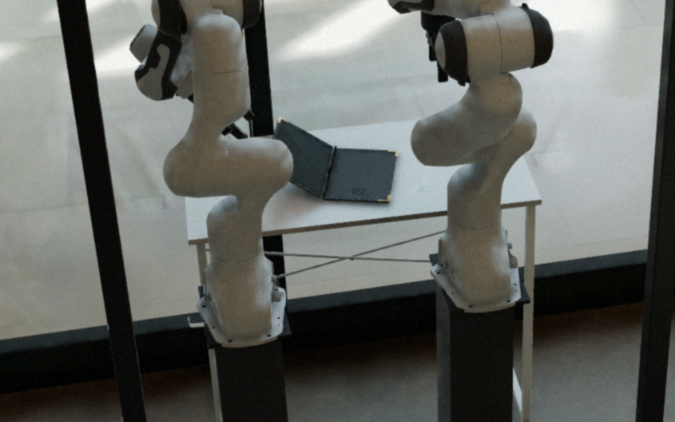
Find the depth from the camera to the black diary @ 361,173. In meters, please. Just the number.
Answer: 4.0
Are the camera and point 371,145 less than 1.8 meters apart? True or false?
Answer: False
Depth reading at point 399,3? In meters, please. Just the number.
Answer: 3.5
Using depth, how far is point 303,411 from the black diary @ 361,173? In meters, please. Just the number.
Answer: 0.8
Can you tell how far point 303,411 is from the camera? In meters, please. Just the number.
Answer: 4.5
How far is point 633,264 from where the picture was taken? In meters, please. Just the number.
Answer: 4.7
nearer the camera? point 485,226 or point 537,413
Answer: point 485,226
